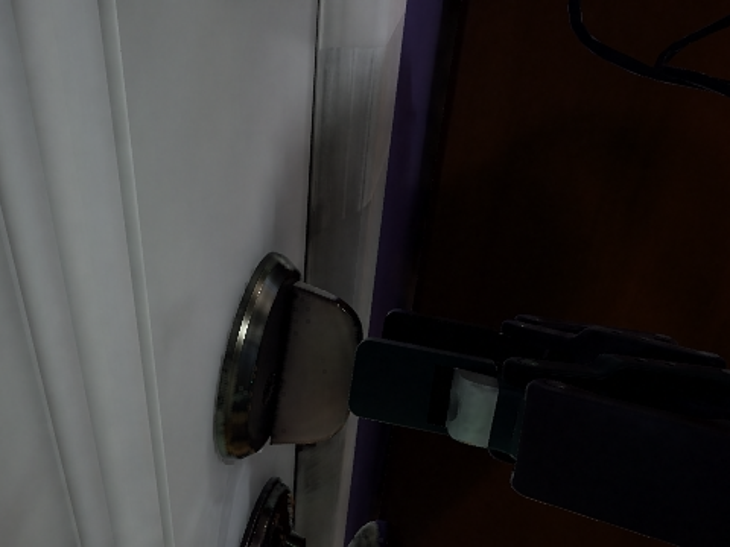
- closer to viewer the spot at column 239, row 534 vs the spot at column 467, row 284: the spot at column 239, row 534
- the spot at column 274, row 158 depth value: 22.6 centimetres
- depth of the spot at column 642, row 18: 56.2 centimetres
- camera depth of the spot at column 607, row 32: 57.2 centimetres
